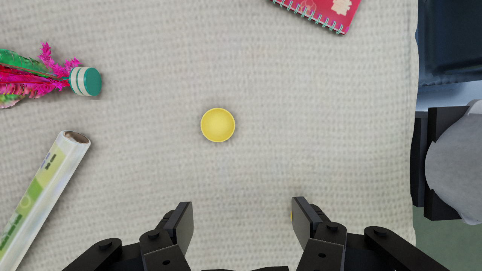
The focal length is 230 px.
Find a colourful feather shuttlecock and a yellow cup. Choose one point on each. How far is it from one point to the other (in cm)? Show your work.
Colourful feather shuttlecock: pixel (88, 81), depth ≈ 29.9 cm
Yellow cup: pixel (218, 121), depth ≈ 33.6 cm
Gap in the image plane ≈ 17.0 cm
Depth gap = 33.6 - 29.9 = 3.7 cm
Straight-line distance = √(gap in the image plane² + depth gap²) = √(17.0² + 3.7²) = 17.4 cm
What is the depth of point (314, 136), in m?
0.35
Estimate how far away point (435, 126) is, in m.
0.34
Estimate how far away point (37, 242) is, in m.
0.36
